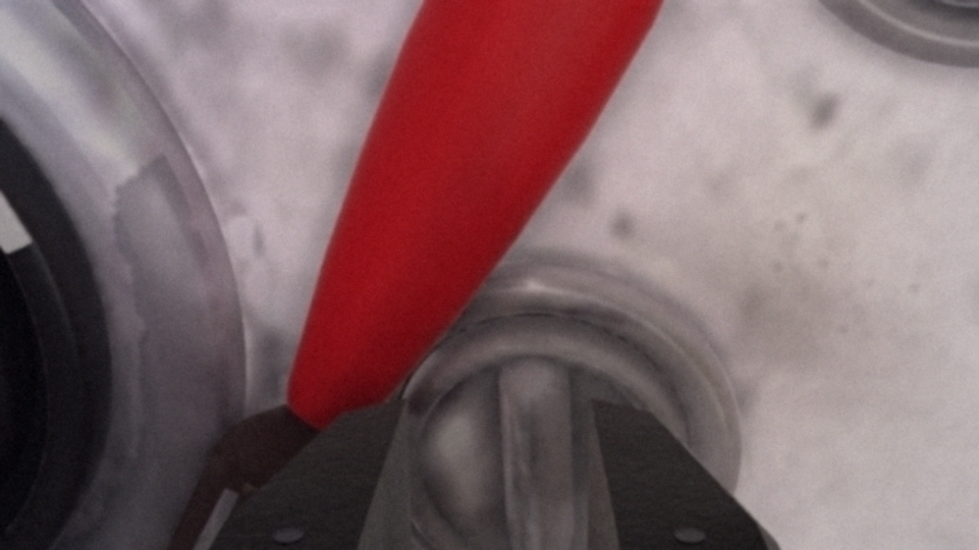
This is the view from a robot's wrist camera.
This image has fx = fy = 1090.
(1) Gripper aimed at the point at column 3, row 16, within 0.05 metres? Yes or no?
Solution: No.
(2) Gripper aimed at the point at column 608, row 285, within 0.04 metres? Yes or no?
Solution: Yes.
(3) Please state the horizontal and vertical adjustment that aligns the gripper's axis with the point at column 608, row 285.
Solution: It's 1.4 centimetres right and 2.2 centimetres up.
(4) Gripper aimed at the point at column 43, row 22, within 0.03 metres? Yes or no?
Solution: No.
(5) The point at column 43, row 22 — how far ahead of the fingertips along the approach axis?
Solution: Looks like 1.5 centimetres.
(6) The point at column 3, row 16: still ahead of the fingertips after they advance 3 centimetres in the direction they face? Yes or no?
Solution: No.
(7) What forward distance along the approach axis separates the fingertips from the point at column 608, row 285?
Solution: 1.4 centimetres along the approach axis.
